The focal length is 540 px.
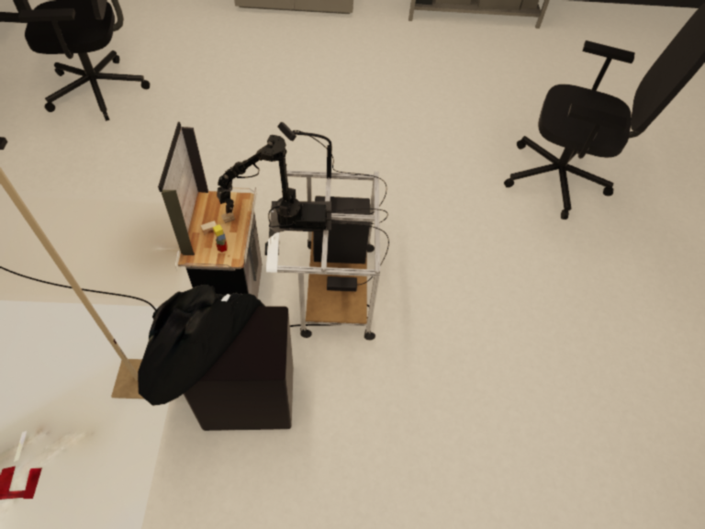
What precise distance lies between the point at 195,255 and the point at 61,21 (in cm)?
198.6

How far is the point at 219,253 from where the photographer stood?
215.0cm

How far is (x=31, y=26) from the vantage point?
307.1 cm

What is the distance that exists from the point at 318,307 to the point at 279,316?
45.3cm

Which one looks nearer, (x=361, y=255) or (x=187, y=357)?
(x=187, y=357)

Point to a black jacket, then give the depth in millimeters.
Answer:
(180, 323), 1926 millimeters

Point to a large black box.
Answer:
(248, 390)

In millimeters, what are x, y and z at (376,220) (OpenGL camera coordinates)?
(101, 181, -2243)

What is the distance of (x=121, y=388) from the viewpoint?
7.696 ft

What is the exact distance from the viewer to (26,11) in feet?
9.117

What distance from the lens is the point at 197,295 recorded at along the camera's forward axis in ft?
6.564

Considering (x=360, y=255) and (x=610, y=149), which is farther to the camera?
(x=610, y=149)

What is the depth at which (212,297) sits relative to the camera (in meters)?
1.985

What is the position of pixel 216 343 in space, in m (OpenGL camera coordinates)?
(-0.484, -0.282, -1.912)

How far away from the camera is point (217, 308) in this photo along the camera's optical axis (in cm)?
196.4

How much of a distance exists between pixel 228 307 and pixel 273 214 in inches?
17.89

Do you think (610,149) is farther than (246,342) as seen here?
Yes

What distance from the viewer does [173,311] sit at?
1.951 meters

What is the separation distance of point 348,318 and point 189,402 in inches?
30.45
